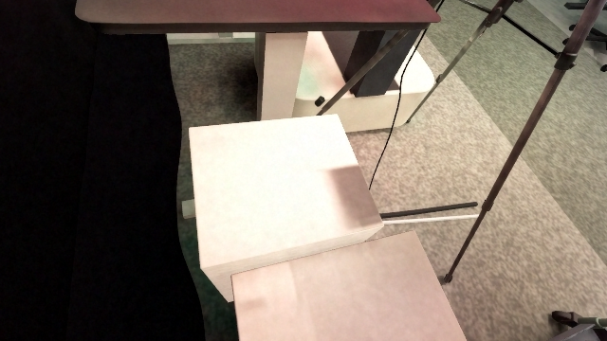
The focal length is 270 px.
Relative to the camera, is the light stand at [501, 7] nearer than the spot at [190, 159]?

Yes

Relative to the camera, is the spot at [396, 84] farther off than the spot at [238, 33]?

No

which one is more distant the spot at [357, 334] or the spot at [285, 111]

spot at [285, 111]

What's the range from the camera to the spot at [426, 45]? Give it in m. Leave out the unit.

1.962

please estimate depth for the spot at [275, 326]
Give it in m. Leave out the unit.

0.413

